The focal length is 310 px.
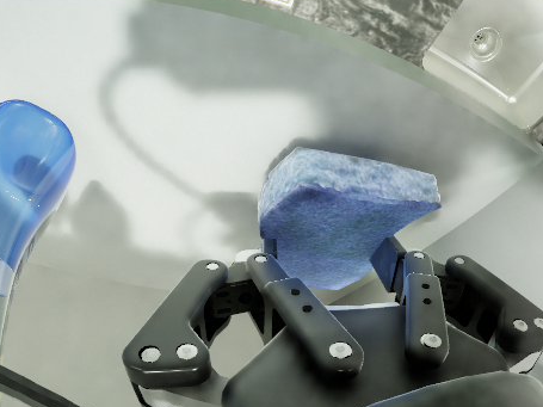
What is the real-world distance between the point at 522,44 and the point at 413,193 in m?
0.973

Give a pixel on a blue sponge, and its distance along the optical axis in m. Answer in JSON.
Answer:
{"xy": [363, 204], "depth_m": 0.116}

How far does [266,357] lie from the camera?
76 millimetres

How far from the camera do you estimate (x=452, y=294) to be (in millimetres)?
116

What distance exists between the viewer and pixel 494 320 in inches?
3.99

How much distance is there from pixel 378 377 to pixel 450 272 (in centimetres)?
6.9

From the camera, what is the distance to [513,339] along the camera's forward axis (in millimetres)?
72

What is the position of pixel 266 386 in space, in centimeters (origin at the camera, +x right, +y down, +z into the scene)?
(-0.1, 4.4, 6.7)

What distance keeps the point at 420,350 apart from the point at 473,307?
0.218ft

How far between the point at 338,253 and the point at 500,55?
3.136ft

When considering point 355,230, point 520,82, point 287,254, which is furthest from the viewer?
point 520,82

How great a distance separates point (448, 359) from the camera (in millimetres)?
70

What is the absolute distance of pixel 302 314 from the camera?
83 millimetres

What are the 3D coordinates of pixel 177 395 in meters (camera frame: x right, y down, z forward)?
(-0.024, 0.050, 0.068)

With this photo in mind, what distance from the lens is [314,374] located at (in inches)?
2.77

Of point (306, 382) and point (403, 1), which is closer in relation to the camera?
point (306, 382)

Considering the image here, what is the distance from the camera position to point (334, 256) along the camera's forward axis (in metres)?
0.157

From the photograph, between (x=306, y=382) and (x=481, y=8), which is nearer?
(x=306, y=382)
